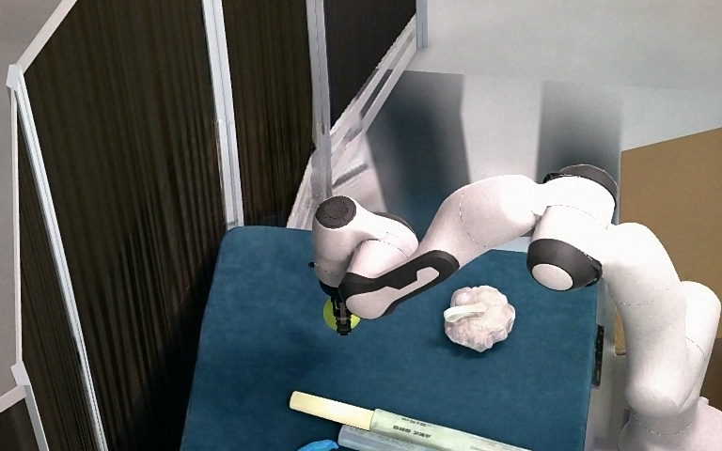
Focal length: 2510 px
What's the minimum gripper opening that fits around the loofah? Give it in cm.
Answer:
12 centimeters
Distance of the loofah from the lens? Give it in cm.
Answer:
455 centimeters
